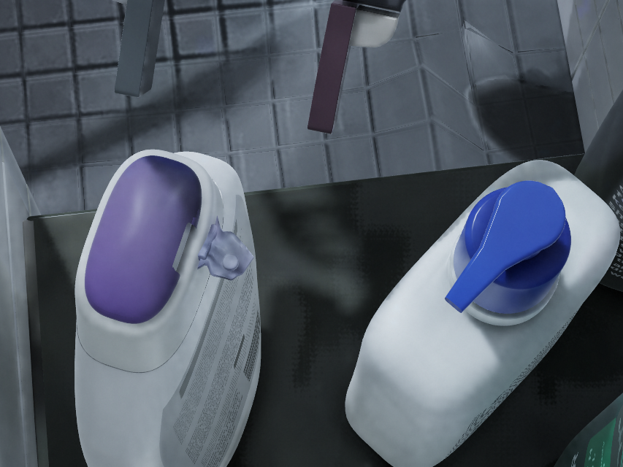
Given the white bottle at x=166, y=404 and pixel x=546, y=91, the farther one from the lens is pixel x=546, y=91.
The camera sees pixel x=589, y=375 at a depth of 0.643 m.
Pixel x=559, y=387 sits 0.642 m from the camera.
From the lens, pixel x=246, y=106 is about 1.668 m away.
